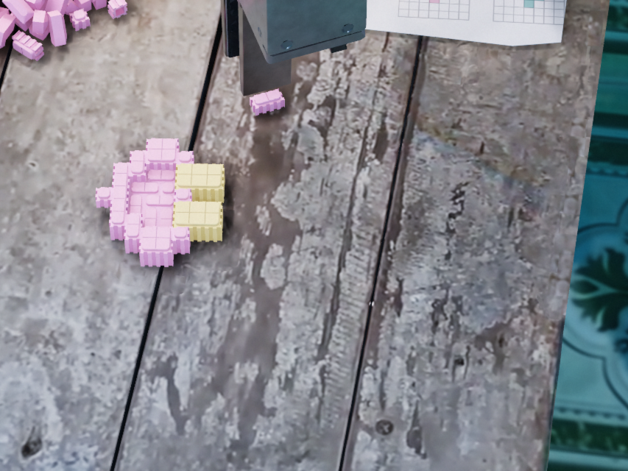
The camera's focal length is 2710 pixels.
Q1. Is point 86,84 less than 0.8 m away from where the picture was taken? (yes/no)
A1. no

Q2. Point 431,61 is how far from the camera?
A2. 1.30 m

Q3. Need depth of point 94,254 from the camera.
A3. 1.23 m

